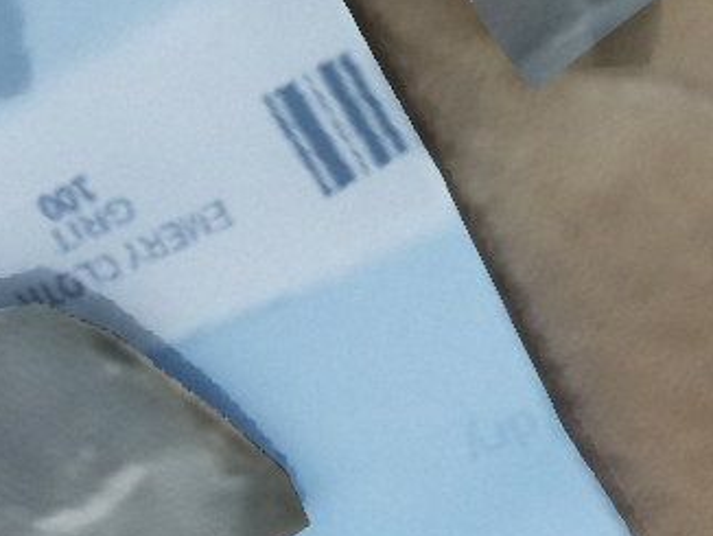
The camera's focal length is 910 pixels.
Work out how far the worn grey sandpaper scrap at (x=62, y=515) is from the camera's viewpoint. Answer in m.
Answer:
0.127
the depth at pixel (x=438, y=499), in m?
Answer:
0.132
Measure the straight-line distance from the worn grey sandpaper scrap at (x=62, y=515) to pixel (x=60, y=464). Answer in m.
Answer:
0.008
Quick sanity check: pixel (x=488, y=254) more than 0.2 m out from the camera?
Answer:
nope
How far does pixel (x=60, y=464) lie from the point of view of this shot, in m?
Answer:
0.123
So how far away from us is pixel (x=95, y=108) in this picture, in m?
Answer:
0.104
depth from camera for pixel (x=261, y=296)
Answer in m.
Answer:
0.118
